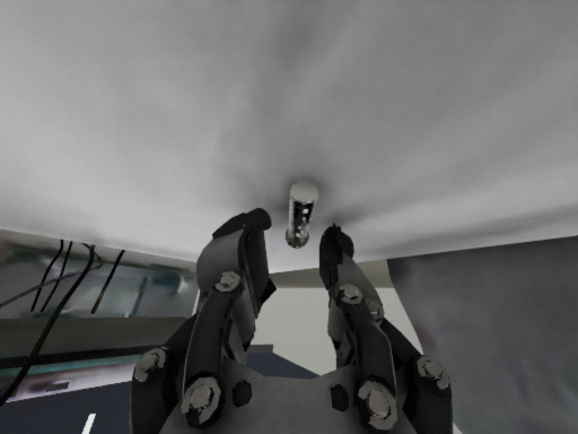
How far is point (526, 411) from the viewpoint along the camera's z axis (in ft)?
0.478

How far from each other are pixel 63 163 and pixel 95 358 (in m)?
0.255

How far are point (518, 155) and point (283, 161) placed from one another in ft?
0.249

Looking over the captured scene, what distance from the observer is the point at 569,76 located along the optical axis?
4.3 cm

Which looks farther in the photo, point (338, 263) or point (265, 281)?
point (265, 281)

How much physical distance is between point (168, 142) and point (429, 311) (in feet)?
0.739

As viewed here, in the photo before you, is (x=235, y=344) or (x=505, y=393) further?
(x=505, y=393)

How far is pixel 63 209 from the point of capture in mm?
156

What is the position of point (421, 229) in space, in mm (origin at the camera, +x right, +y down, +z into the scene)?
(83, 8, 127)

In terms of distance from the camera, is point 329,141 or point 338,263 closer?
point 329,141

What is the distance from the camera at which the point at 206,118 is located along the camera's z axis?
0.062 metres

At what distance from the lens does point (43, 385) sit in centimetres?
18.8

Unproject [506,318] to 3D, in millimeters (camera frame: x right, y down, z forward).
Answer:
(158, 73, 147)

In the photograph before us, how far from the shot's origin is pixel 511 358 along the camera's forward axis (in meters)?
0.147

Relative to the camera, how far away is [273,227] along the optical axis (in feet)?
0.489

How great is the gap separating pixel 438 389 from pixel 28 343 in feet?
1.334

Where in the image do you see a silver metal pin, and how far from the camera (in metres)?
[298, 207], 0.087 metres

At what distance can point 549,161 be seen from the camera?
65 millimetres
